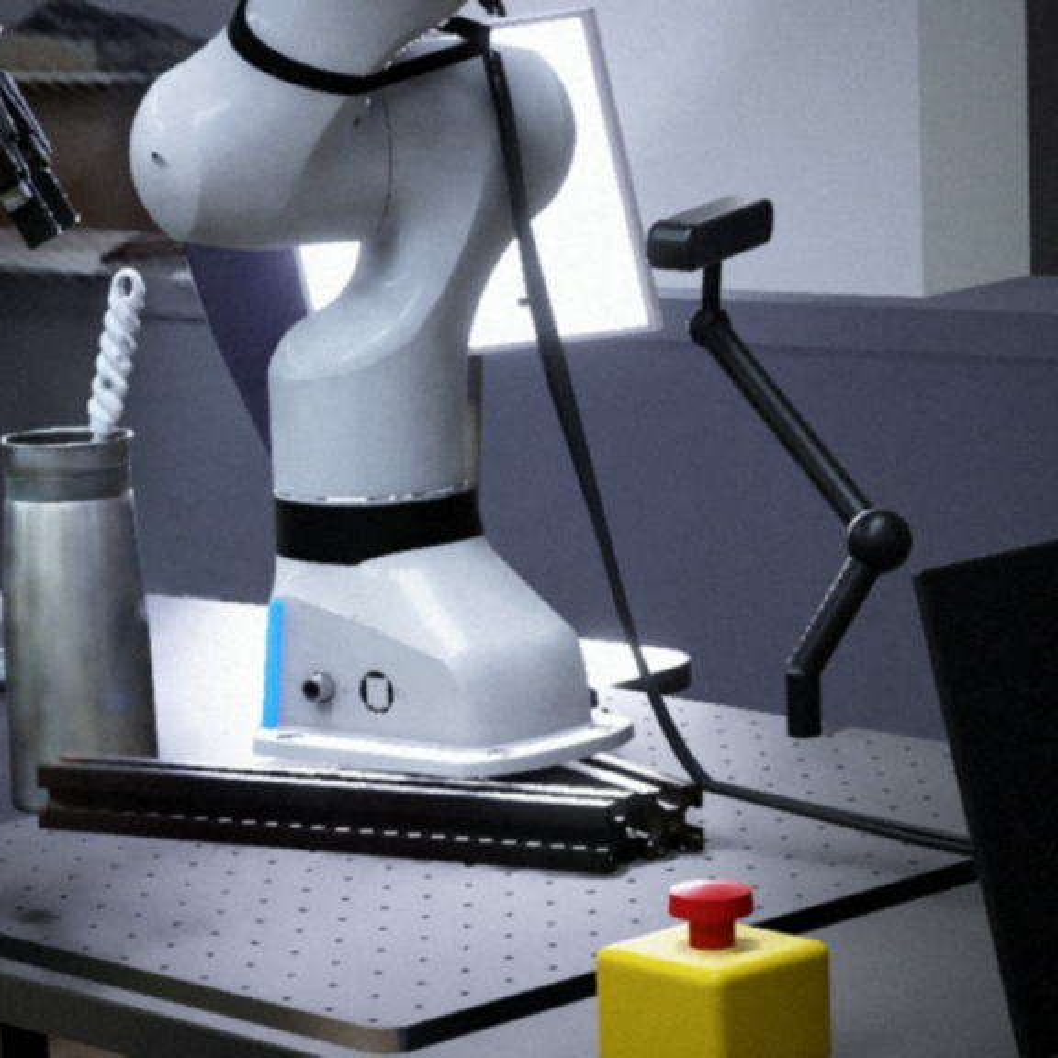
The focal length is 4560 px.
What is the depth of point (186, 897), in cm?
243.7
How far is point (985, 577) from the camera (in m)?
2.090
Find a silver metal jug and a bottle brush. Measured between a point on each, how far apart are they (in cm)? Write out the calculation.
Silver metal jug: at (74, 612), depth ≈ 279.9 cm
Bottle brush: at (105, 421), depth ≈ 279.3 cm
Offset in the image plane ≈ 11.9 cm
Depth offset = 279.9 - 279.3 = 0.6 cm
Total distance = √(offset in the image plane² + depth offset²) = √(11.9² + 0.6²) = 11.9 cm
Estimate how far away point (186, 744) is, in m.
3.024
